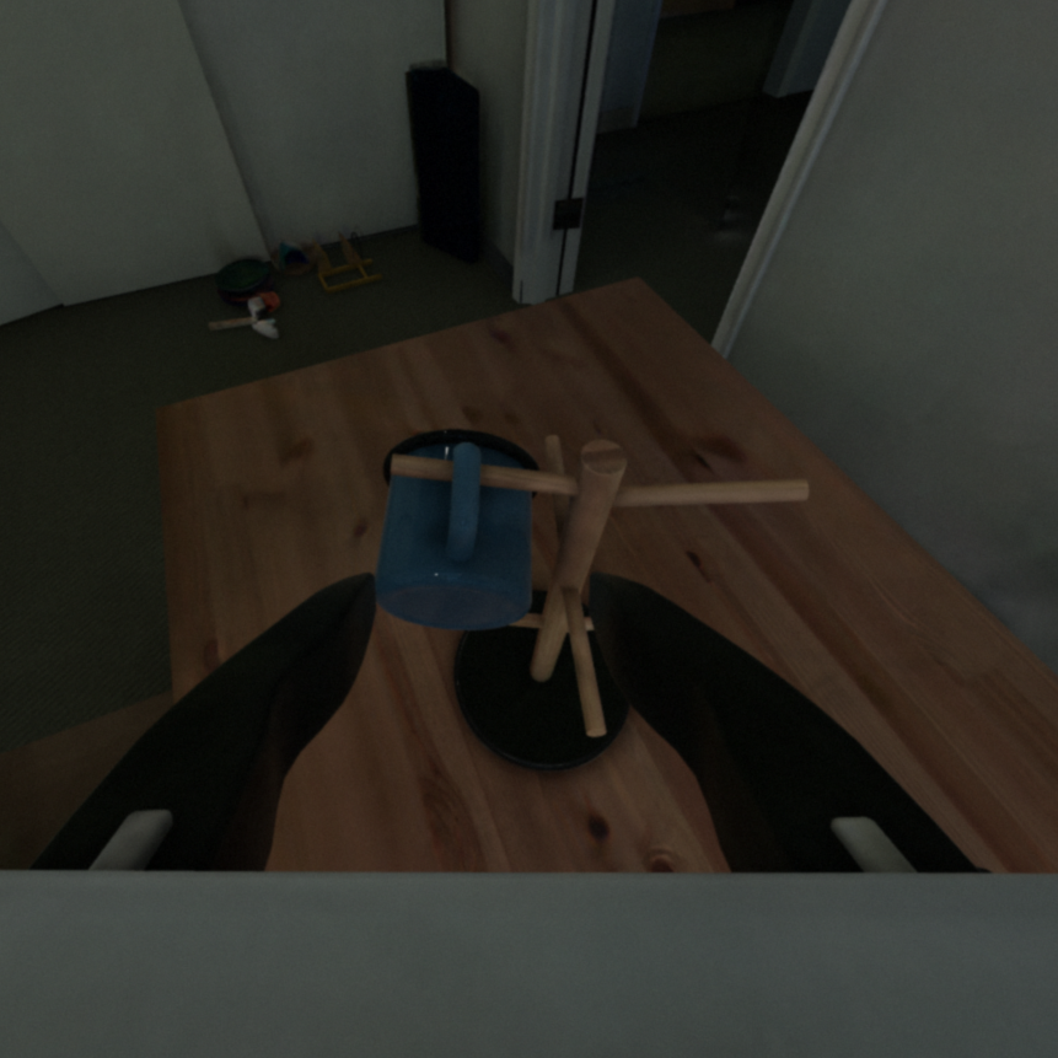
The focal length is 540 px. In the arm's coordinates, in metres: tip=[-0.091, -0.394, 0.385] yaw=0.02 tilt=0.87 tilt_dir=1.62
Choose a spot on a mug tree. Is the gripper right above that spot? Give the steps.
Mug tree: at (542, 693)
Going straight down, the gripper lands at: (479, 789)
Offset right in the image: about 0.056 m
Offset up in the image: about 0.070 m
Image right, in the arm's axes = (cos(yaw), sin(yaw)) = (cos(0.02), sin(0.02)) = (1.000, 0.020)
Image up, in the arm's axes = (-sin(yaw), cos(yaw)) = (-0.020, 1.000)
Move = offset right * image right + offset up * image up = 0.056 * (1.000, 0.020) + 0.070 * (-0.020, 1.000) = (0.055, 0.071) m
Goal = tip + move = (-0.091, -0.394) + (0.055, 0.071) = (-0.036, -0.323) m
Length of the move = sqrt(0.055^2 + 0.071^2) = 0.090 m
Lined up (within 0.02 m)? 0.090 >= 0.02, so no
